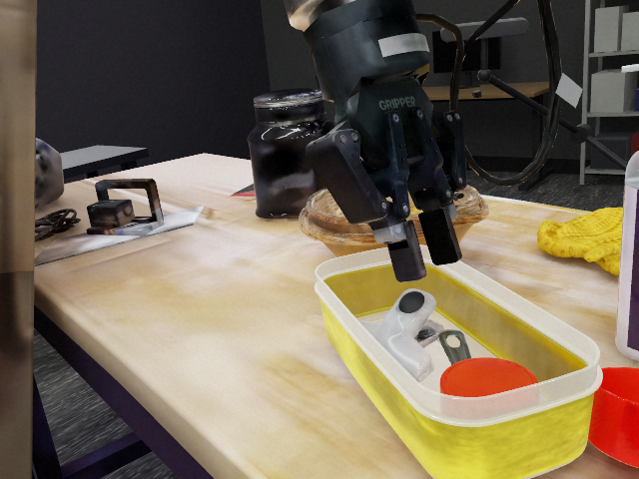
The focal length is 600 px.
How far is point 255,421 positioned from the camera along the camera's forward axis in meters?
0.422

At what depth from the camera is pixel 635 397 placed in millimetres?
375

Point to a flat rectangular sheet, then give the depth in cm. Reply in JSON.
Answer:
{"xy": [72, 247], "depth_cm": 85.5}

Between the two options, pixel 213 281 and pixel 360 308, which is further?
pixel 213 281

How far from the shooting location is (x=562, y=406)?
317mm

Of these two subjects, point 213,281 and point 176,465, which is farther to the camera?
point 213,281

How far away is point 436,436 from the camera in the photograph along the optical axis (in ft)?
1.044

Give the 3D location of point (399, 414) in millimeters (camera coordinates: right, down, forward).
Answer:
(48, 104, 357)

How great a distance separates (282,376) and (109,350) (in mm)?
185

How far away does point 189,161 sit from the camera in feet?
4.790

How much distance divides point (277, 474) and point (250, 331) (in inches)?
7.87

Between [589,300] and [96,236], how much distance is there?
2.237 feet

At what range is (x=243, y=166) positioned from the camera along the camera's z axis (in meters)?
1.329

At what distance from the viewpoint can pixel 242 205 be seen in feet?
3.290

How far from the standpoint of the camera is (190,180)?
1.242 meters

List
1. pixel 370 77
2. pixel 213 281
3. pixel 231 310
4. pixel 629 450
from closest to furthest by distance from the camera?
1. pixel 629 450
2. pixel 370 77
3. pixel 231 310
4. pixel 213 281

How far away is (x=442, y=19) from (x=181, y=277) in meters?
0.424

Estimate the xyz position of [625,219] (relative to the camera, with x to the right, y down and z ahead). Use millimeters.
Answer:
(216, -14, 424)
